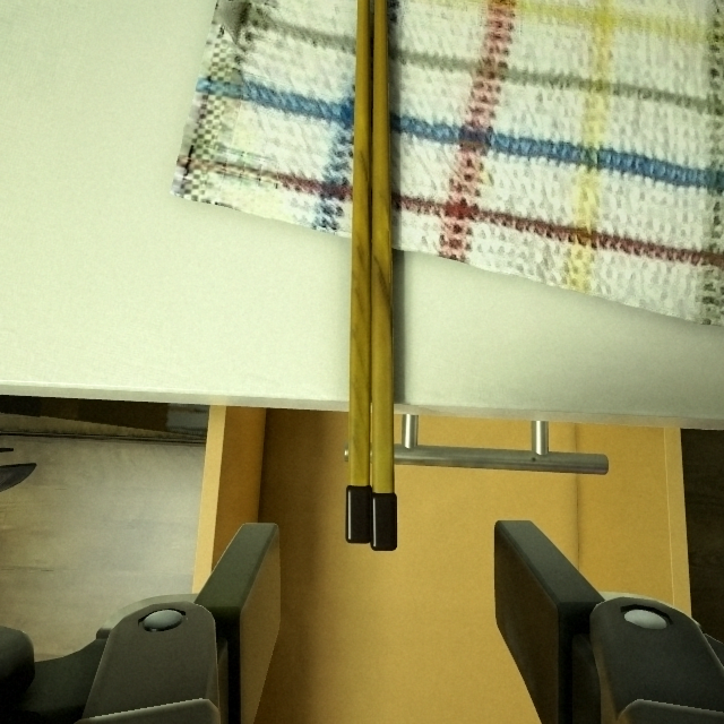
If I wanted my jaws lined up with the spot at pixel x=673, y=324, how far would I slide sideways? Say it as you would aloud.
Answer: right by ten centimetres
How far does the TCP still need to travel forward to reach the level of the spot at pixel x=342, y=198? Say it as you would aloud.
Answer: eight centimetres
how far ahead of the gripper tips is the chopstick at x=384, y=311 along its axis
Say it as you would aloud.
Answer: seven centimetres
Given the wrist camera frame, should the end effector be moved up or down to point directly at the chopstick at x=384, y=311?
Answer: up
